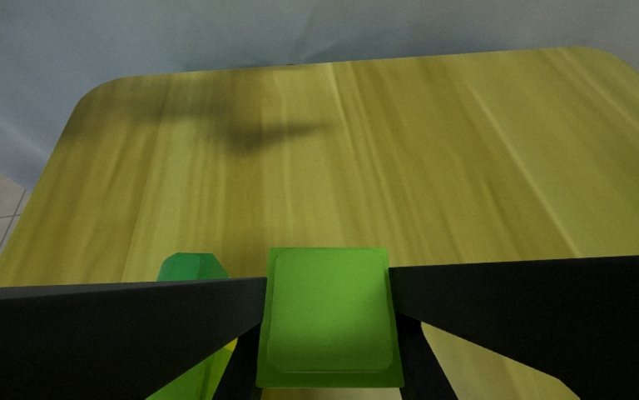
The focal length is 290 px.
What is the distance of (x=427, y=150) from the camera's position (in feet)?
0.863

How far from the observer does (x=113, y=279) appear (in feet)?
0.654

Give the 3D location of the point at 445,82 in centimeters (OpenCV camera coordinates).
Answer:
(13.5, -12.6, 31.6)

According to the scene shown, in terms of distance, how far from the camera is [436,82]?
31.6 cm

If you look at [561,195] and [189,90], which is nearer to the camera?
[561,195]

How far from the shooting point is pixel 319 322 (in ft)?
0.210

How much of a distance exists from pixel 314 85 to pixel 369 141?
9.5 cm

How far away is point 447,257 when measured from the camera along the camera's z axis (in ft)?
0.684

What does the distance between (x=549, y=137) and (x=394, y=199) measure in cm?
16.7

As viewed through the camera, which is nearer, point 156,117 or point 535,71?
point 156,117

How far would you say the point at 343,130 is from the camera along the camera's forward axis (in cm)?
27.6

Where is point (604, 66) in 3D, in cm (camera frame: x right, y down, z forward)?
(32.1, -15.1, 33.2)

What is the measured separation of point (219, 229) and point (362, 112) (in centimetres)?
17.4

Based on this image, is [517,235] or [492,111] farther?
[492,111]

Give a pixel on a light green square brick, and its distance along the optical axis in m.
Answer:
(344, 290), 0.068 m

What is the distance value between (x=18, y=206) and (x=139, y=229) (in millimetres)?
1328

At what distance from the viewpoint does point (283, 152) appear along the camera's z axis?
0.261 meters

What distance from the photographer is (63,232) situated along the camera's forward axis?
0.716ft
